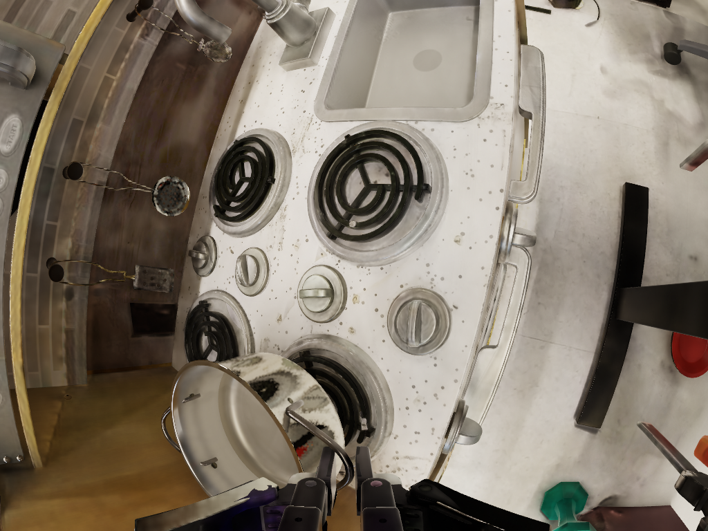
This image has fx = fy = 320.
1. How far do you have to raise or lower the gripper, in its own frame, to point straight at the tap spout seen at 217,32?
Up: 32.4cm
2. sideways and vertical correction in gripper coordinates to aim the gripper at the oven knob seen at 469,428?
Right: 11.4cm, then down: 3.4cm
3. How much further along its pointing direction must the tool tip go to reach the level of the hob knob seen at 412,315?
Roughly 7.4cm
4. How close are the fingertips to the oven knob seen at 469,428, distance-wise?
Roughly 17.0cm
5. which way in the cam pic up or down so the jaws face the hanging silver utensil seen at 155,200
Up
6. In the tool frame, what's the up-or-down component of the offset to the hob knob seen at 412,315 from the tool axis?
Up: 7.8cm
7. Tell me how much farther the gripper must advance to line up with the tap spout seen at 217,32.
Roughly 2.9cm
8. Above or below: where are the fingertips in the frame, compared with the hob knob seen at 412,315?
Below
